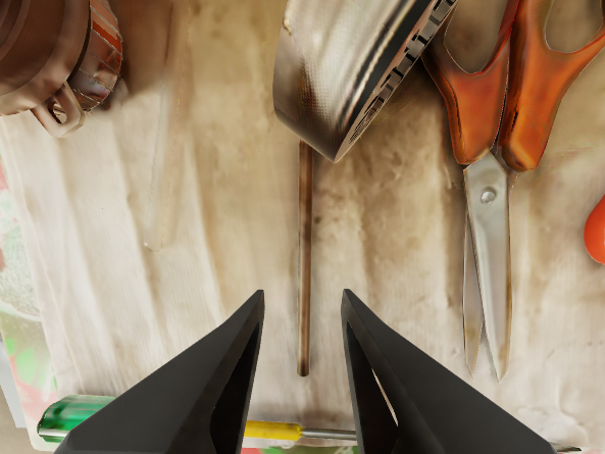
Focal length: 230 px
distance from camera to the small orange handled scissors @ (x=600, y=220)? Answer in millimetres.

123 millimetres

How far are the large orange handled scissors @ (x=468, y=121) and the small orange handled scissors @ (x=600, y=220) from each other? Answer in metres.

0.089 metres

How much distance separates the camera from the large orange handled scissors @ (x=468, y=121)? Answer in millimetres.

122 millimetres

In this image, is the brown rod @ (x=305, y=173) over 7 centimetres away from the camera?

yes

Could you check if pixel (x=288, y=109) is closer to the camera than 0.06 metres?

no

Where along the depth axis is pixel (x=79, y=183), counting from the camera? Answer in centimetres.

16.1 centimetres

